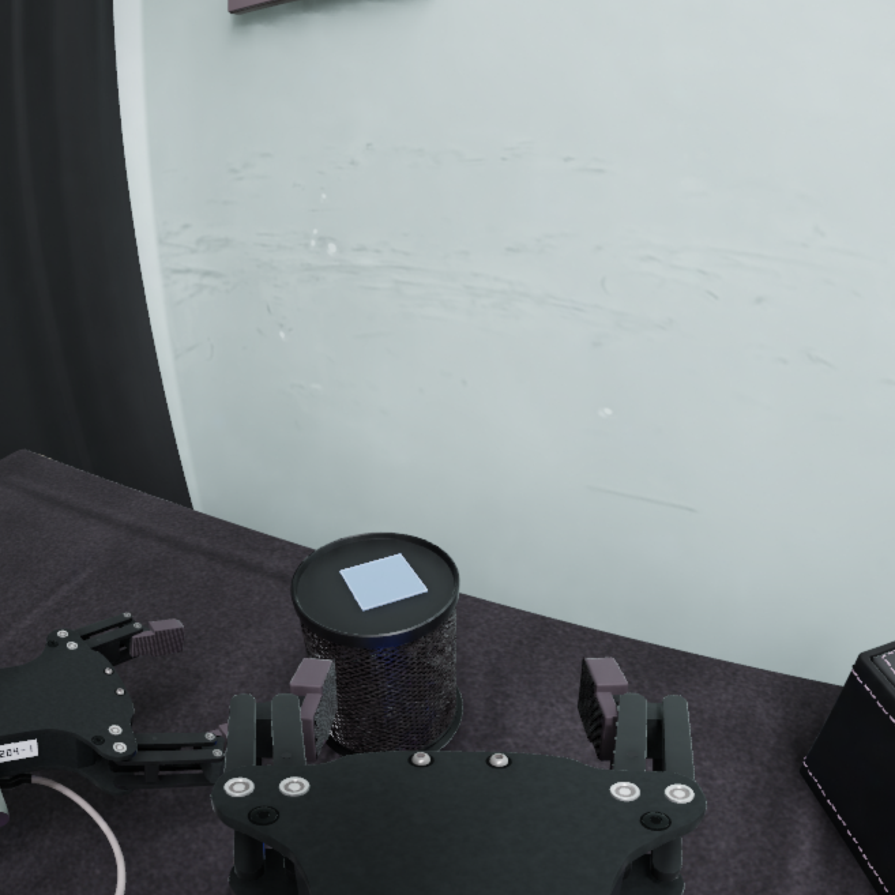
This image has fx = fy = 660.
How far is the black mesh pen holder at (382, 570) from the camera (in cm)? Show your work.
Physical size ~ 7.6 cm
Edge pixels: (305, 647), (456, 638)
Size in pixels = sqrt((456 - 305)**2 + (647 - 638)**2) = 151 px
Depth = focal length * physical size / size in pixels = 660 * 7.6 / 151 = 33.2 cm
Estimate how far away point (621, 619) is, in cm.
74.6
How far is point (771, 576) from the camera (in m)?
0.635
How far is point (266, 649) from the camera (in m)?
0.414
